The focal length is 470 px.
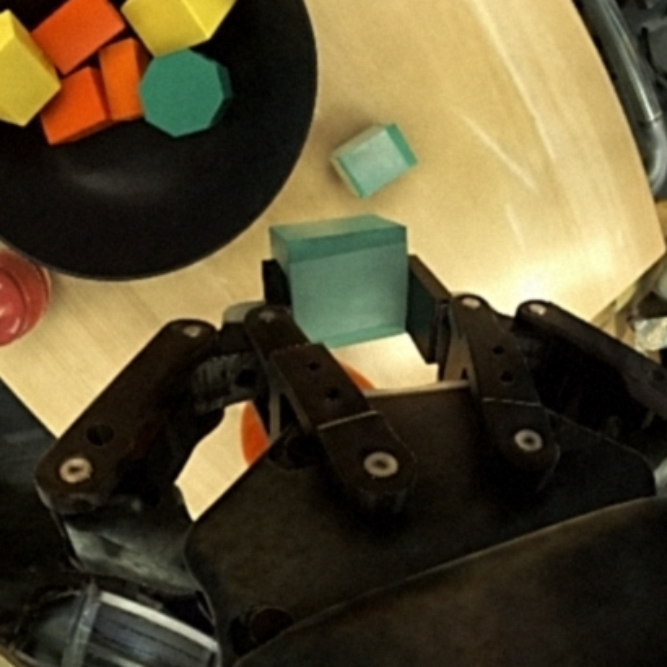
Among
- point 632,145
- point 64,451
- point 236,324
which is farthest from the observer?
point 632,145

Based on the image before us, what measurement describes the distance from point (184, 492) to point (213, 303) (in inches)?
5.94

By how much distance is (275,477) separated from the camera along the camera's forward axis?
0.074 meters

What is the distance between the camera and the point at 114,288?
0.821 feet

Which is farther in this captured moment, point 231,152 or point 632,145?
point 632,145

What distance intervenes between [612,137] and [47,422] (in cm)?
43.1

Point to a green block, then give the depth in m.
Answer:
(334,259), 0.140 m

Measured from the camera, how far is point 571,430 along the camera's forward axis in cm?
8.5

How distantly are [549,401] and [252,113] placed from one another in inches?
7.27

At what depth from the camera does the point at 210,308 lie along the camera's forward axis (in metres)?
0.265

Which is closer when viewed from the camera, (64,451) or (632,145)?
(64,451)

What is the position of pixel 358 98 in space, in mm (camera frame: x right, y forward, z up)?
(16, 230, 124)

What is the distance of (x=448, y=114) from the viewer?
9.51 inches

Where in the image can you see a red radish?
[18,292]

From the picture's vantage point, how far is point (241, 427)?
239mm

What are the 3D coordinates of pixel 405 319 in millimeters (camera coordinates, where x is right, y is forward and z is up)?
(24, 156, 4)

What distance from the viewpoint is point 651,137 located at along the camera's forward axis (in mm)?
299

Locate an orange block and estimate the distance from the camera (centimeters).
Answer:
(77,23), 15.2 centimeters

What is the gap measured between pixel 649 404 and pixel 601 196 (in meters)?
0.244

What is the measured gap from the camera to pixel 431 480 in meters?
0.075
